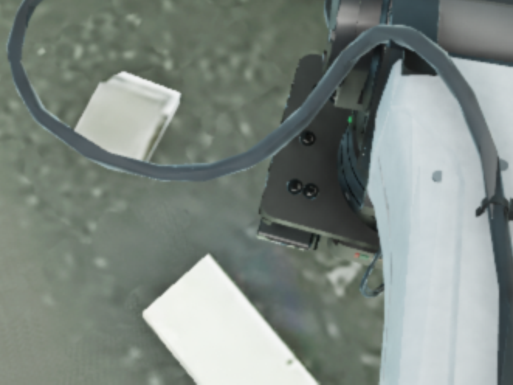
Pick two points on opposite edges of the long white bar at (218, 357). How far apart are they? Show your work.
True size ≈ 3.9 cm
Endpoints: (193, 379), (265, 318)
Size in pixels = √((265 - 193)² + (379 - 318)²) = 94 px
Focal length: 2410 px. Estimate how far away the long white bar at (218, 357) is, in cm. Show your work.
Distance from the camera = focal length · true size / size in pixels = 2410 · 3.9 / 94 = 100.0 cm
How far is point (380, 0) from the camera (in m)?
0.72
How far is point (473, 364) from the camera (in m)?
0.62
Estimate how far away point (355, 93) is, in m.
0.75
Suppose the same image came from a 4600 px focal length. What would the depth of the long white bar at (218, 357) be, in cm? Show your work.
Distance from the camera = focal length · true size / size in pixels = 4600 · 3.9 / 94 = 190.9 cm
